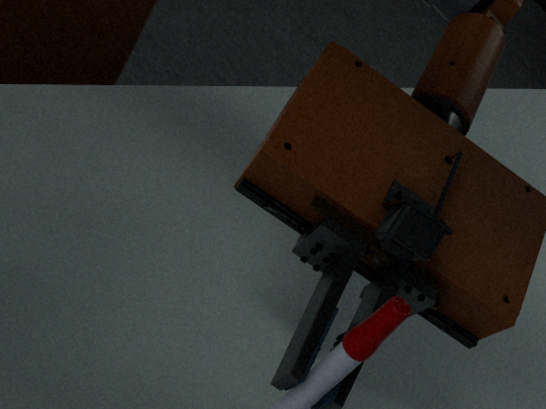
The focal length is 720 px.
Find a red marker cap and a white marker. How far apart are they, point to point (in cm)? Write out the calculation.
Red marker cap: at (365, 332), depth ≈ 29.5 cm
White marker: at (332, 364), depth ≈ 30.9 cm
Gap across the image ≈ 2.0 cm
Depth gap = 30.9 − 29.5 = 1.4 cm
Straight-line distance = √(gap across the image² + depth gap²) = √(2.0² + 1.4²) = 2.4 cm
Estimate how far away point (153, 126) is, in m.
0.559
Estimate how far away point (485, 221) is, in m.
0.384
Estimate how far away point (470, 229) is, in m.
0.377
